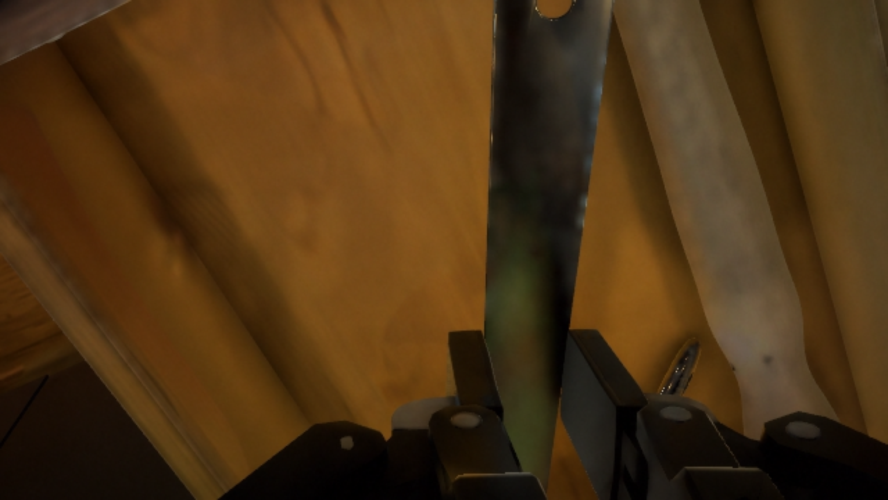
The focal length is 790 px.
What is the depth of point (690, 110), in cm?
28.1
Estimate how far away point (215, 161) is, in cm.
31.5
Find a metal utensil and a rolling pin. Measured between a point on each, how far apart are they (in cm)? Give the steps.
Metal utensil: pixel (686, 361), depth ~ 35.3 cm
Rolling pin: pixel (688, 114), depth ~ 28.2 cm
Gap across the image ~ 10.0 cm
Depth gap = 35.3 - 28.2 = 7.1 cm
Distance = sqrt(gap across the image**2 + depth gap**2) = sqrt(10.0**2 + 7.1**2) = 12.3 cm
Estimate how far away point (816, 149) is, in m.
0.301
